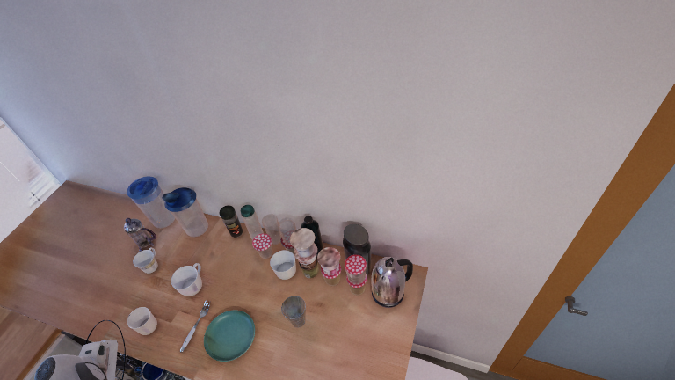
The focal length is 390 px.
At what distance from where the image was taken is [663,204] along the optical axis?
104.6cm

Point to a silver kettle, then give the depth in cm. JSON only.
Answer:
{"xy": [390, 272], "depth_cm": 133.1}

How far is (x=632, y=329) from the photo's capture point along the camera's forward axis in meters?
1.499

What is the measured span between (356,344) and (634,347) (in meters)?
1.164

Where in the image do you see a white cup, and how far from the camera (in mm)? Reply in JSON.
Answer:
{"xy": [144, 325], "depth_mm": 1414}

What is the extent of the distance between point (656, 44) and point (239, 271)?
58.27 inches

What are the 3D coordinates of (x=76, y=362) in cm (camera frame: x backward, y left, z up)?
(-108.2, 73.0, -48.2)

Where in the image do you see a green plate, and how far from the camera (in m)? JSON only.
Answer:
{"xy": [231, 340], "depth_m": 1.421}

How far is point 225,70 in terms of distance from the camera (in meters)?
1.141

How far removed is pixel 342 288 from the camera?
5.024 feet

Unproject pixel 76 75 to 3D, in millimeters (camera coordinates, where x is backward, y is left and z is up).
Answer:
(-1389, 934, 411)

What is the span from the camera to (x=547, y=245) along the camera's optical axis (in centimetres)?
124.4

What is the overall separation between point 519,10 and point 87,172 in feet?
6.586

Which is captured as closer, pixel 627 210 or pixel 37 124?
pixel 627 210

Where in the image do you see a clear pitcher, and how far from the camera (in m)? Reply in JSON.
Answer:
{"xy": [195, 218], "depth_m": 1.680}

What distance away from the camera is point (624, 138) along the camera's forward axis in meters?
0.897

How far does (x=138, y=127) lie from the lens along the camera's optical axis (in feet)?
4.929

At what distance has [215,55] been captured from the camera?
111.1cm

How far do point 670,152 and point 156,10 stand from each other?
1.357m

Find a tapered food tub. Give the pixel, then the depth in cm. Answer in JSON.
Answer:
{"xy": [304, 243], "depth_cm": 140.2}

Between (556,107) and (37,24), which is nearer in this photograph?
(556,107)

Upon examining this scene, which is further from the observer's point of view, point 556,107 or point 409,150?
point 409,150
